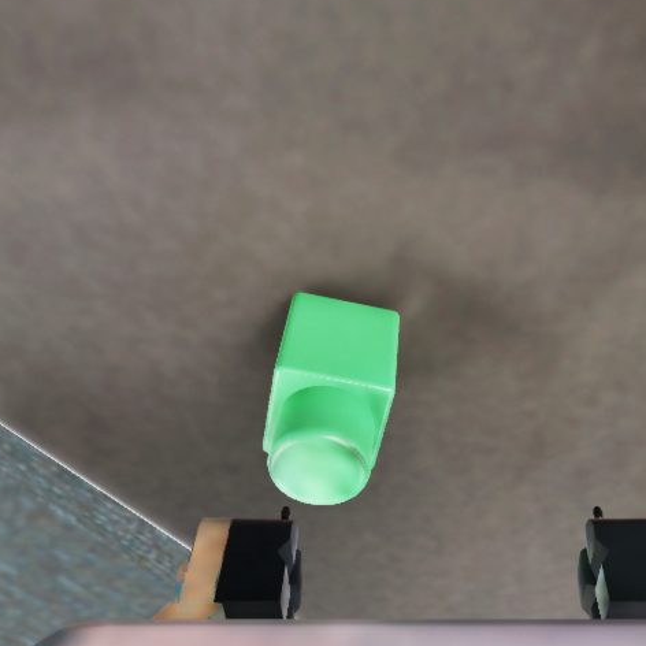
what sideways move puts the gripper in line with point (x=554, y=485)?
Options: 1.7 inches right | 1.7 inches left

1.7 inches right

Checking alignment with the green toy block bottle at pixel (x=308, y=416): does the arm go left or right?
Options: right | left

left

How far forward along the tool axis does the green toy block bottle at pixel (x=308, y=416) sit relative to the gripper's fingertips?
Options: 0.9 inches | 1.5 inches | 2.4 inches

2.4 inches

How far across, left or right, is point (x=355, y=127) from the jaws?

0.8 inches left.

